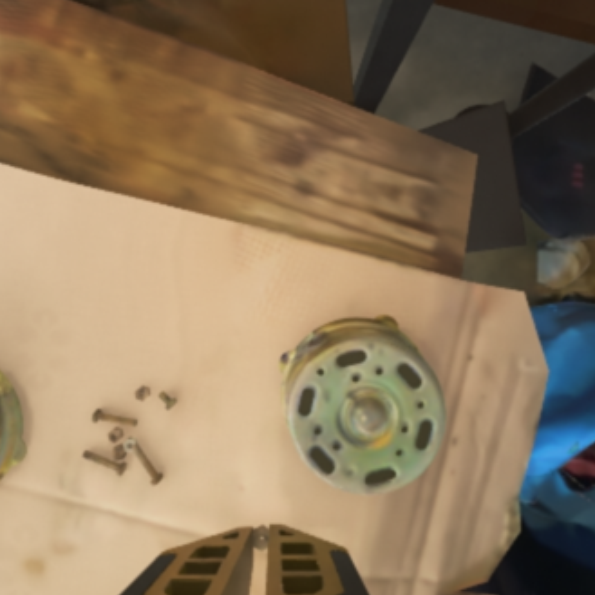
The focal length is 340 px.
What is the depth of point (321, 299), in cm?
19.0
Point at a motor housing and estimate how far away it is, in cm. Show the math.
Location: (357, 366)
Opposite edges: (289, 430), (439, 380)
Size in the image = √((439 − 289)² + (430 − 380)²) = 158 px
True size ≈ 7.4 cm
Distance = focal length × true size ÷ size in the image = 340 × 7.4 ÷ 158 = 15.9 cm
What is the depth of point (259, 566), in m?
0.186
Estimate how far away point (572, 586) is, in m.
0.432
